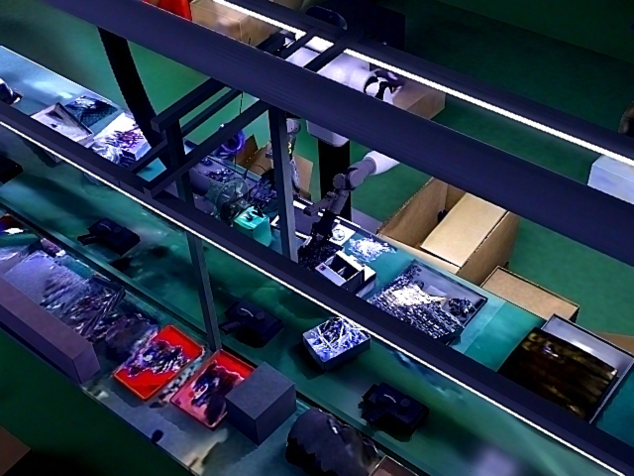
Where along the depth axis is the point at x=203, y=200, counting from the camera in m?
3.59

Depth to the point at x=249, y=467, please. In m, please.
2.72

Determine the distance from the point at x=103, y=365 to the point at x=107, y=327. In m, please.
0.17

Looking at this photo, what's the depth of the point at x=127, y=470 in m?
3.56

Which is at a greater distance from the camera, the point at x=484, y=416 or the point at x=34, y=207?
point at x=34, y=207

